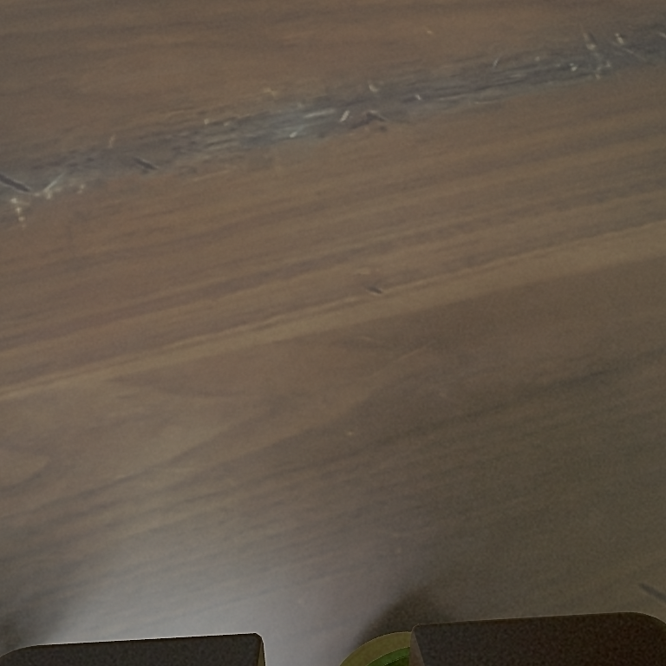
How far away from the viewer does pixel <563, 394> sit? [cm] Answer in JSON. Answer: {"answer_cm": 22.3}
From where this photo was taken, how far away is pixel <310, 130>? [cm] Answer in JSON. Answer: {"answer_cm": 24.8}
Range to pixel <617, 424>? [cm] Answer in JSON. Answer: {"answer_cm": 22.1}
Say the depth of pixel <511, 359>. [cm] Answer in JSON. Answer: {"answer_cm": 22.6}
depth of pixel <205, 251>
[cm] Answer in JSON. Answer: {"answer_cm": 23.3}
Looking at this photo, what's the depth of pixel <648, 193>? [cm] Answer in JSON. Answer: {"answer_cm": 24.7}
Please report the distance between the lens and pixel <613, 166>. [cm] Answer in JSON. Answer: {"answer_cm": 25.0}
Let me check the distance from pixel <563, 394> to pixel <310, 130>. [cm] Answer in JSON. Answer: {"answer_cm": 13.2}
